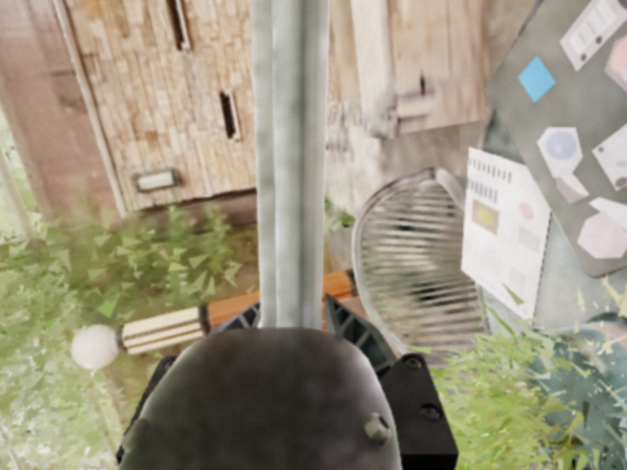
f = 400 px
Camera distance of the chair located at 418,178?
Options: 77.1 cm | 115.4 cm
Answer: 77.1 cm
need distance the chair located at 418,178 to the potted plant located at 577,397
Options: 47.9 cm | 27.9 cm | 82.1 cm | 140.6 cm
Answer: 47.9 cm
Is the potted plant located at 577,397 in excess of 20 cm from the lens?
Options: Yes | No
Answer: Yes
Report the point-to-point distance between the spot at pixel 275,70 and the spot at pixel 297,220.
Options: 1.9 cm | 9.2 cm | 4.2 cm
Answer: 4.2 cm
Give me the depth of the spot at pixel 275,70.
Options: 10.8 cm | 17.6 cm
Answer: 10.8 cm
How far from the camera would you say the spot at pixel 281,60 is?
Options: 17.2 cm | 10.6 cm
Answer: 10.6 cm
